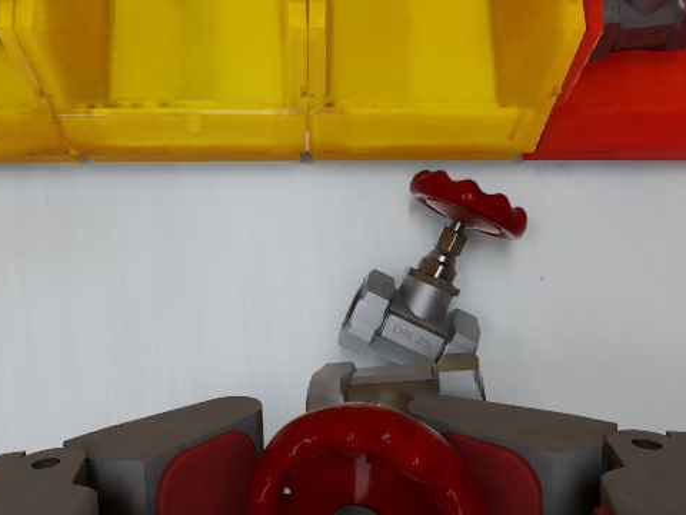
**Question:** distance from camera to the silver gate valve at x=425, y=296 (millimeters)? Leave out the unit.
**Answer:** 272

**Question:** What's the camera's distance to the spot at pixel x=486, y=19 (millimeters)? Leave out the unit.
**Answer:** 324

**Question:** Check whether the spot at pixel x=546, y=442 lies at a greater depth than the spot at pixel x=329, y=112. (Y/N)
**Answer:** N.

